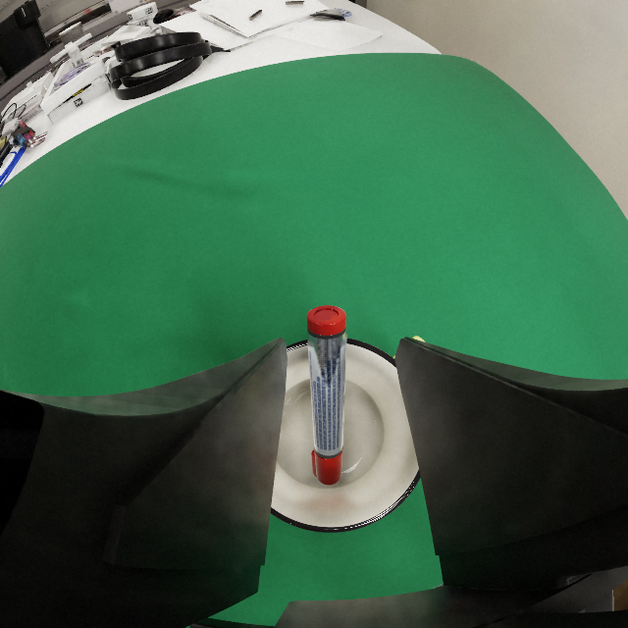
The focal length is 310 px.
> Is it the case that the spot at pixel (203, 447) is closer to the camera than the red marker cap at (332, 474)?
yes
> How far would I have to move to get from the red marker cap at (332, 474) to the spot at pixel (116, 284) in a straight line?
10.1 inches
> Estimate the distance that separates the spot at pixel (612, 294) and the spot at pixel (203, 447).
17.4 inches
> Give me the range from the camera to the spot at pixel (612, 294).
10.1 inches
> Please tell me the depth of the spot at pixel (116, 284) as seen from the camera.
10.3 inches
